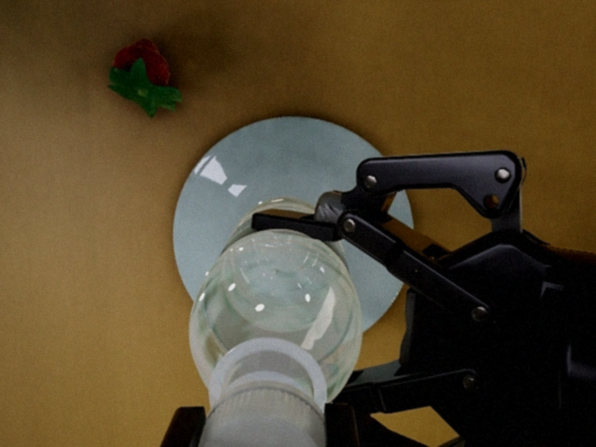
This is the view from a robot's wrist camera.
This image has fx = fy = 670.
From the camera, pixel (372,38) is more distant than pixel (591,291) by 0.203 m.
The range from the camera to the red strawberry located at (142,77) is 0.396 m.
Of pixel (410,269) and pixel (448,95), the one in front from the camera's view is pixel (410,269).
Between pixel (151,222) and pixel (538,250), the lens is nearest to pixel (538,250).
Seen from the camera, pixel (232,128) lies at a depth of 0.430 m.
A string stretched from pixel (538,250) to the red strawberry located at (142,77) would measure 0.256 m.
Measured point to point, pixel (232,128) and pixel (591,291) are 0.266 m apart.
